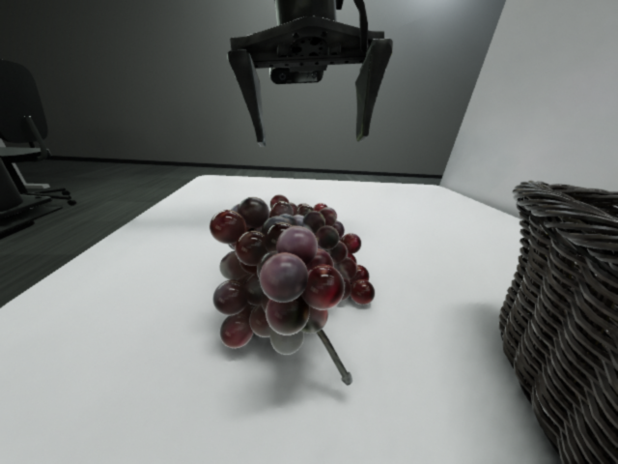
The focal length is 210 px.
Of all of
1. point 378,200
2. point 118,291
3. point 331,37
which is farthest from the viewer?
point 378,200

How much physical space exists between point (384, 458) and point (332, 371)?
0.125ft

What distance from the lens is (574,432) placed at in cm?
8.0

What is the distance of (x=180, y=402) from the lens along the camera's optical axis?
0.324ft

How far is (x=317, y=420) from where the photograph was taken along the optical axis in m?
0.10

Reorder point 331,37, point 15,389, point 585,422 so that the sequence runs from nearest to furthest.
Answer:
point 585,422 < point 15,389 < point 331,37

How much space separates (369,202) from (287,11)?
27.3cm

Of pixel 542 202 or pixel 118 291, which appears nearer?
pixel 542 202

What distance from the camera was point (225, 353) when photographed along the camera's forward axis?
0.397 ft

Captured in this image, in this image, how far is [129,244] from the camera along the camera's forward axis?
21.1 cm

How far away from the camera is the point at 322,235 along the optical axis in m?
0.15

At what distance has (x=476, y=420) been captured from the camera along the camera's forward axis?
101 millimetres

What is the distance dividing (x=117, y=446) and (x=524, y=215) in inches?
9.06

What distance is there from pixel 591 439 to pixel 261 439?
12.1 centimetres

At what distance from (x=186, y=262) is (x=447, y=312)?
222 mm

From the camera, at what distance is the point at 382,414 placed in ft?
0.33

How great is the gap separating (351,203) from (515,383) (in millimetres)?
287

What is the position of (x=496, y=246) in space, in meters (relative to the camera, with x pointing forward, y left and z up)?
(0.263, -0.236, -0.018)

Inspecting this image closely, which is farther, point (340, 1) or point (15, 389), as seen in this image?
point (340, 1)

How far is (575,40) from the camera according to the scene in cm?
30.4

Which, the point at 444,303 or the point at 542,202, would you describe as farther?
the point at 444,303

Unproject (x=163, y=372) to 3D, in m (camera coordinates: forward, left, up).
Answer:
(0.110, 0.076, -0.074)

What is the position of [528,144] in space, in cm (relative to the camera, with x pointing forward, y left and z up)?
(36.1, -37.8, 15.0)
